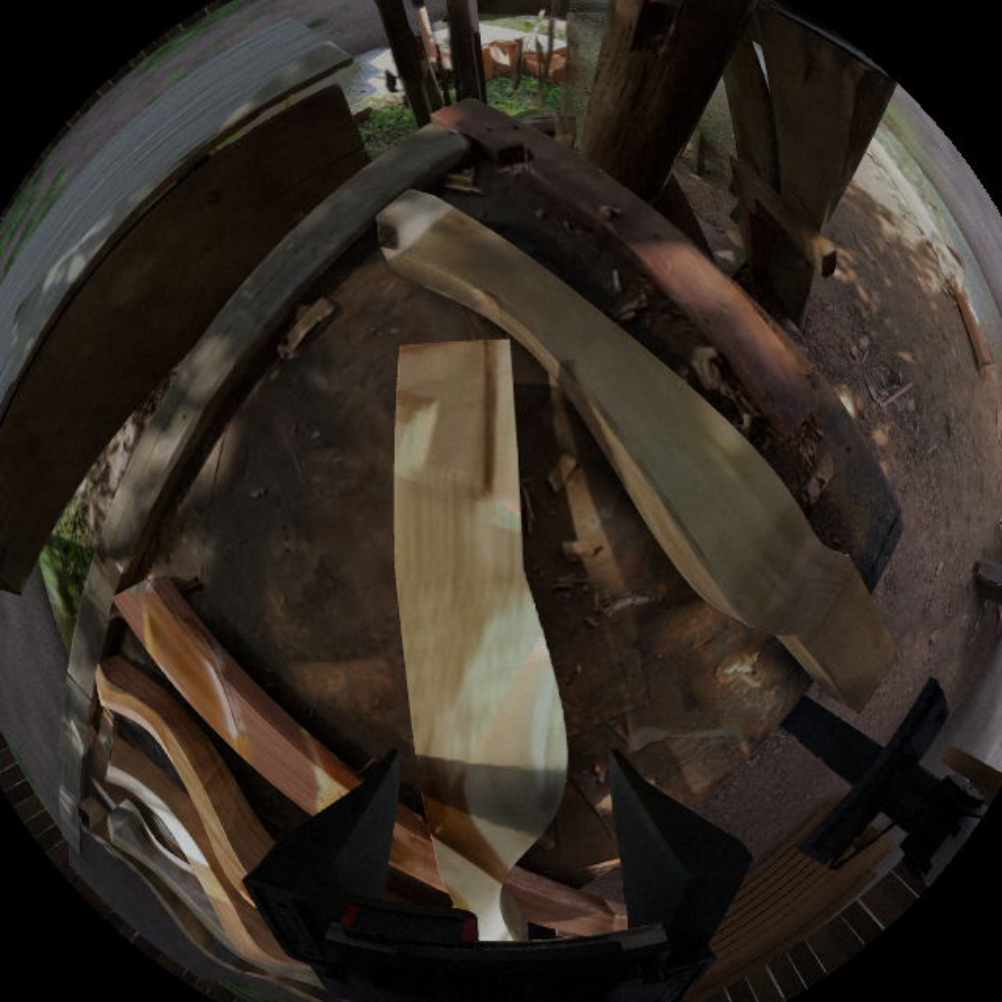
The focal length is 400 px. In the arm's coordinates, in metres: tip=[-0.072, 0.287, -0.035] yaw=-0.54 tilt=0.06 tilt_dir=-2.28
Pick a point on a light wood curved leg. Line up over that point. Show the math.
Light wood curved leg: pixel (818, 591)
Where the gripper would land: (505, 711)
Gap right in the picture ~ 0.164 m
Gap up in the picture ~ 0.068 m
Picture right, in the arm's axes = (cos(yaw), sin(yaw)) = (cos(-0.54), sin(-0.54)) = (0.858, -0.514)
Picture up, in the arm's axes = (-sin(yaw), cos(yaw)) = (0.514, 0.858)
Move = gap right * picture right + gap up * picture up = 0.164 * (0.858, -0.514) + 0.068 * (0.514, 0.858) = (0.176, -0.026) m
New position = tip + move = (-0.072, 0.287) + (0.176, -0.026) = (0.104, 0.261) m
Length of the move = sqrt(0.176**2 + (-0.026)**2) = 0.178 m
Lined up before moving (within 0.02 m)? 0.178 >= 0.02, so no
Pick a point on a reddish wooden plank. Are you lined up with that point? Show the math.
Reddish wooden plank: pixel (157, 614)
Where the gripper would land: (505, 711)
Gap right in the picture ~ -0.236 m
Gap up in the picture ~ 0.037 m
Picture right, in the arm's axes = (cos(yaw), sin(yaw)) = (cos(-0.54), sin(-0.54)) = (0.858, -0.514)
Picture up, in the arm's axes = (-sin(yaw), cos(yaw)) = (0.514, 0.858)
Move = gap right * picture right + gap up * picture up = -0.236 * (0.858, -0.514) + 0.037 * (0.514, 0.858) = (-0.183, 0.153) m
New position = tip + move = (-0.072, 0.287) + (-0.183, 0.153) = (-0.255, 0.440) m
Length of the move = sqrt((-0.183)**2 + 0.153**2) = 0.239 m
Lined up (within 0.02 m)? 0.239 >= 0.02, so no
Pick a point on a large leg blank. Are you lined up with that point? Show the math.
Large leg blank: pixel (440, 544)
Where the gripper would land: (505, 711)
Gap right in the picture ~ -0.026 m
Gap up in the picture ~ 0.098 m
Picture right, in the arm's axes = (cos(yaw), sin(yaw)) = (cos(-0.54), sin(-0.54)) = (0.858, -0.514)
Picture up, in the arm's axes = (-sin(yaw), cos(yaw)) = (0.514, 0.858)
Move = gap right * picture right + gap up * picture up = -0.026 * (0.858, -0.514) + 0.098 * (0.514, 0.858) = (0.028, 0.097) m
New position = tip + move = (-0.072, 0.287) + (0.028, 0.097) = (-0.044, 0.384) m
Length of the move = sqrt(0.028**2 + 0.097**2) = 0.101 m
Lined up (within 0.02 m)? 0.101 >= 0.02, so no
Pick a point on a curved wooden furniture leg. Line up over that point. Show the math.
Curved wooden furniture leg: pixel (210, 777)
Where the gripper would land: (505, 711)
Gap right in the picture ~ -0.222 m
Gap up in the picture ~ -0.096 m
Picture right, in the arm's axes = (cos(yaw), sin(yaw)) = (cos(-0.54), sin(-0.54)) = (0.858, -0.514)
Picture up, in the arm's axes = (-sin(yaw), cos(yaw)) = (0.514, 0.858)
Move = gap right * picture right + gap up * picture up = -0.222 * (0.858, -0.514) + (-0.096) * (0.514, 0.858) = (-0.240, 0.032) m
New position = tip + move = (-0.072, 0.287) + (-0.240, 0.032) = (-0.312, 0.319) m
Length of the move = sqrt((-0.240)**2 + 0.032**2) = 0.242 m
Lined up before moving (within 0.02 m)? 0.242 >= 0.02, so no
